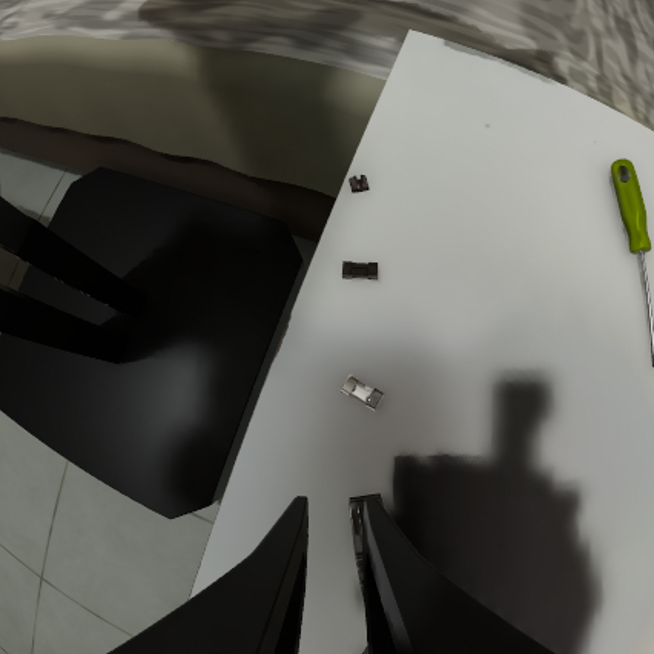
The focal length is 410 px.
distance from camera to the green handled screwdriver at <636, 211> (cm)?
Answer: 20.7 centimeters
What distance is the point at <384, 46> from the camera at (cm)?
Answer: 38.8 centimeters
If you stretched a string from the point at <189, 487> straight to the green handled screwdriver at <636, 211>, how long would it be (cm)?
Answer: 74.3 centimeters
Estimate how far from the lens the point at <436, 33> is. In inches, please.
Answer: 15.5 inches
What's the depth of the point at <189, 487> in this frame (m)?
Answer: 0.674 meters
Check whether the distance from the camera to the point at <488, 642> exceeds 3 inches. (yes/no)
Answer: no
